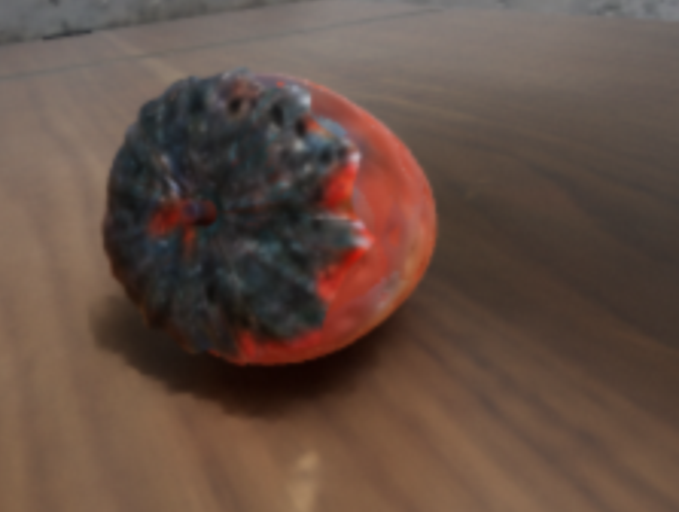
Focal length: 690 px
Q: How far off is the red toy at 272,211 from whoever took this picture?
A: approximately 7.7 cm
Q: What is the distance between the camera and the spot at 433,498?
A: approximately 7.7 cm
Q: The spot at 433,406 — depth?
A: approximately 9.0 cm
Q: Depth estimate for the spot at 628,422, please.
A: approximately 8.8 cm
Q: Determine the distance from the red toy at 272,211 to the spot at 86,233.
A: approximately 8.0 cm
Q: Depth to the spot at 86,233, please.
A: approximately 14.2 cm
